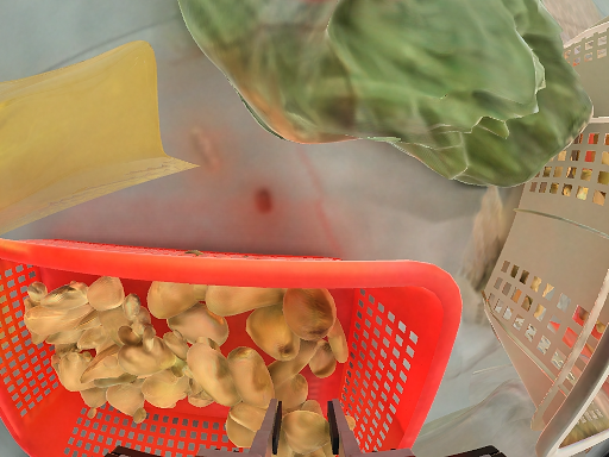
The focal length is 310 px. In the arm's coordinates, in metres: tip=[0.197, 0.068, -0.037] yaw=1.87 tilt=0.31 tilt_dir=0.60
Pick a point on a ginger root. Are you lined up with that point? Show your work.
Ginger root: at (296, 314)
Going straight down, the gripper lands at: (299, 366)
Offset right in the image: about -0.003 m
Offset up in the image: about 0.056 m
Image right, in the arm's axes = (cos(yaw), sin(yaw)) = (cos(1.87), sin(1.87)) = (-0.295, 0.956)
Image up, in the arm's axes = (-sin(yaw), cos(yaw)) = (-0.956, -0.295)
Move = offset right * image right + offset up * image up = -0.003 * (-0.295, 0.956) + 0.056 * (-0.956, -0.295) = (-0.053, -0.019) m
New position = tip + move = (0.197, 0.068) + (-0.053, -0.019) = (0.144, 0.049) m
Distance to move = sqrt((-0.053)^2 + (-0.019)^2) = 0.056 m
Lined up (within 0.02 m)? 0.056 >= 0.02, so no
